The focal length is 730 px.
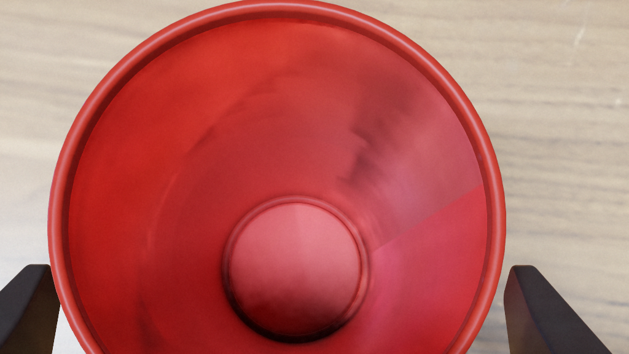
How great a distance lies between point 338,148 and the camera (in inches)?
7.70

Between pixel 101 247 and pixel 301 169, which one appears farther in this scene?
pixel 301 169

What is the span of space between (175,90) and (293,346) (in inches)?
4.71

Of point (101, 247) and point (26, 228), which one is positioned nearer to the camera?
point (101, 247)

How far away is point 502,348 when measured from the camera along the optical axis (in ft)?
0.81

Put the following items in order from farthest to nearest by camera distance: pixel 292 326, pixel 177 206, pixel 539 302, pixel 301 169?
pixel 292 326
pixel 301 169
pixel 177 206
pixel 539 302

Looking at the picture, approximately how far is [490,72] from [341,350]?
4.80 inches

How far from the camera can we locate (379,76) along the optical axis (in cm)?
14.2

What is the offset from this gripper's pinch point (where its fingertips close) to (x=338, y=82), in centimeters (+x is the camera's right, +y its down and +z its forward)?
(1.1, -4.0, 1.4)

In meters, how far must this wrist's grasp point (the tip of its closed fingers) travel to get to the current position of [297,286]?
0.11

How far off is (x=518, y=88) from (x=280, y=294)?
0.371ft

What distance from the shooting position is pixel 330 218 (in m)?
0.25

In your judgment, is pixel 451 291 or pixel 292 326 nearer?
pixel 451 291

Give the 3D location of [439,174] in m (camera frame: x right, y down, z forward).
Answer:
(0.026, 0.000, 0.150)

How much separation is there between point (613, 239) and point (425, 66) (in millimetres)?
162

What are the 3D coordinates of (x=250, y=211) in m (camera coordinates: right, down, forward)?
(-0.022, 0.012, 0.256)

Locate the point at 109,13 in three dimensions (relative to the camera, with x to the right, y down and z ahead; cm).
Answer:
(-7.6, -6.1, 27.0)

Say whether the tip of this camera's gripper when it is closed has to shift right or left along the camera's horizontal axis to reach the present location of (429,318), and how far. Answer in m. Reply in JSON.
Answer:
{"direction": "right", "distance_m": 0.029}

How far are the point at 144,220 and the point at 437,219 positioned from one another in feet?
0.21

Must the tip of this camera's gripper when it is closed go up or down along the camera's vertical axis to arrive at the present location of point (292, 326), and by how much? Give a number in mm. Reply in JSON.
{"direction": "down", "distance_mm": 30}

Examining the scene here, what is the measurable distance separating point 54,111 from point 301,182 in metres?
0.10

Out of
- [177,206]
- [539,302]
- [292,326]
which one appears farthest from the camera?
[292,326]

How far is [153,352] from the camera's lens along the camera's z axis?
14.1 centimetres

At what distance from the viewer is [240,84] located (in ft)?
0.51

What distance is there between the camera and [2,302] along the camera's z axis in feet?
0.41

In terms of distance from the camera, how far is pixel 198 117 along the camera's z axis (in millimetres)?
162

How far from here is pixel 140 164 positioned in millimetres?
153
